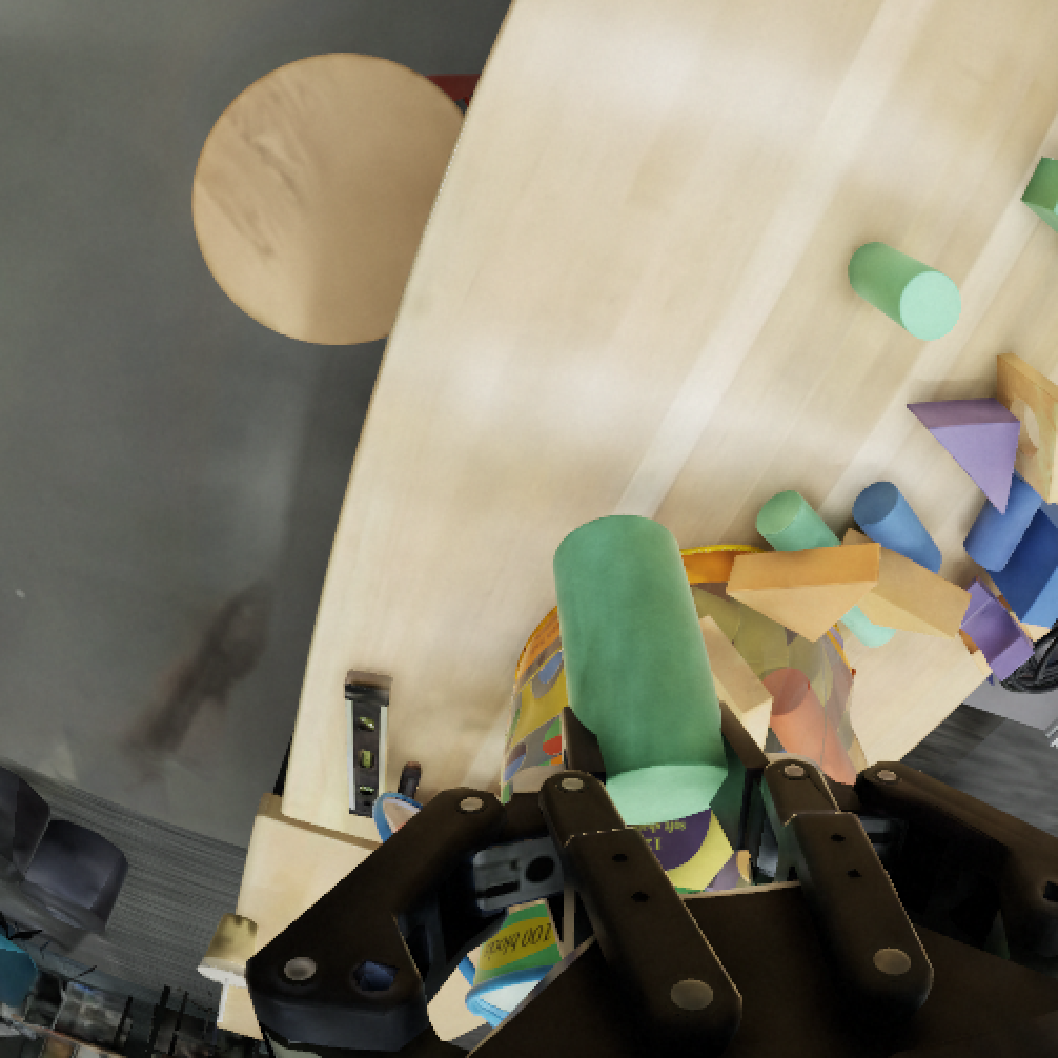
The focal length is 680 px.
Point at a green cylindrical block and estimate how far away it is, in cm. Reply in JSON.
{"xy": [642, 716], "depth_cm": 14.1}
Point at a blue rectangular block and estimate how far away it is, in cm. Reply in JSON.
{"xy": [1040, 568], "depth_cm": 39.0}
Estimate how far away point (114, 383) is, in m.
1.429
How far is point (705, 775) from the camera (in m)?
0.140
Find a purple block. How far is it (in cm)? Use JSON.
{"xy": [998, 432], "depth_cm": 35.2}
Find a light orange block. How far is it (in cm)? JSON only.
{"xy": [901, 604], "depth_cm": 40.8}
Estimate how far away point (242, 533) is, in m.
1.723
